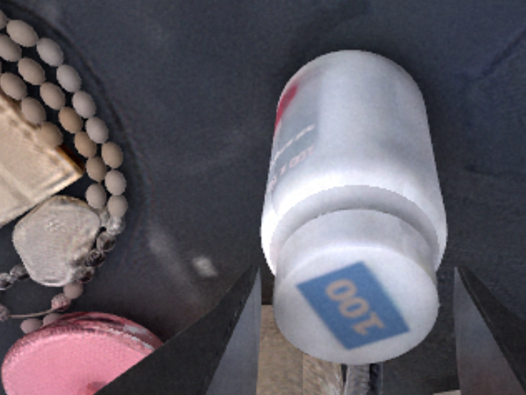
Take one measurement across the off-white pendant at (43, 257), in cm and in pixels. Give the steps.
True size ~ 3.2 cm
Edge pixels: (13, 239), (85, 283)
Size in the image = sqrt((85 - 13)**2 + (283 - 239)**2) = 84 px
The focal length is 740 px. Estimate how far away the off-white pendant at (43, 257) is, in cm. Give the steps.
Distance from the camera = focal length * true size / size in the image = 740 * 3.2 / 84 = 28.2 cm
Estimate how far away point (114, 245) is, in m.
0.283
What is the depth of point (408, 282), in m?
0.174
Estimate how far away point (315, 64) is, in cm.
23.2
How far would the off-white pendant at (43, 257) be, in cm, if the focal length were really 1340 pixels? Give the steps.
Distance from the camera = focal length * true size / size in the image = 1340 * 3.2 / 84 = 51.0 cm
